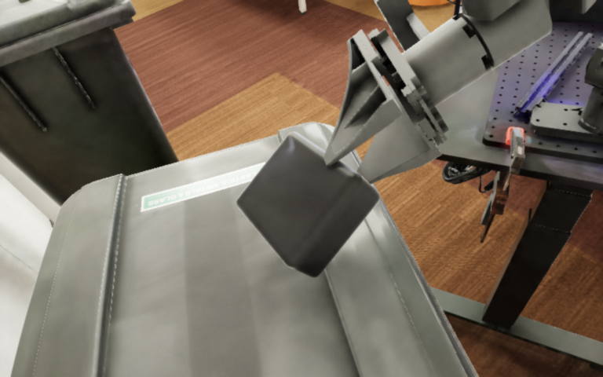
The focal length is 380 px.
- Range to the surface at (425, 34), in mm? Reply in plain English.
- The depth is 350 mm.
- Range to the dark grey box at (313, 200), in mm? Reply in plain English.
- Maybe 329 mm.
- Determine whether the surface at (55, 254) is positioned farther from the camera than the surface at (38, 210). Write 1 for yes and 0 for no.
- 0
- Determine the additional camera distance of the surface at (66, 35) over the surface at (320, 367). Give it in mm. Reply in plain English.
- 435 mm more distance.
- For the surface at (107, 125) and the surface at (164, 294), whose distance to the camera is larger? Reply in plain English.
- I think the surface at (107, 125).
